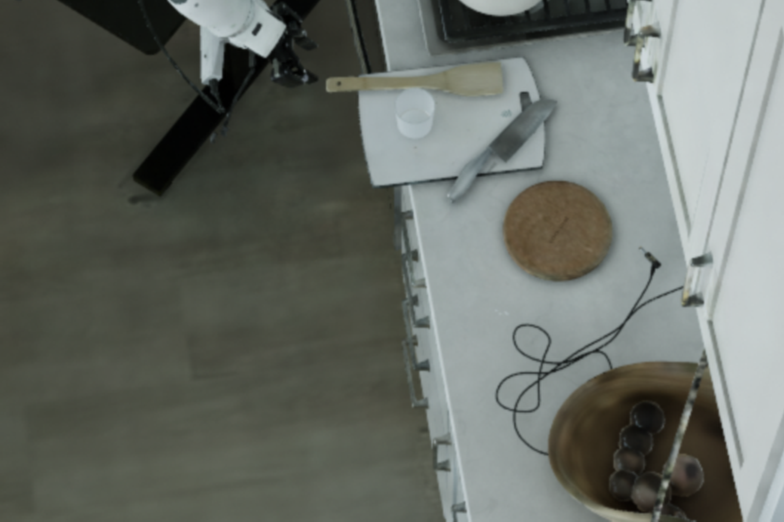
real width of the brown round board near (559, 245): 18 cm
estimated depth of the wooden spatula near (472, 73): 444 cm
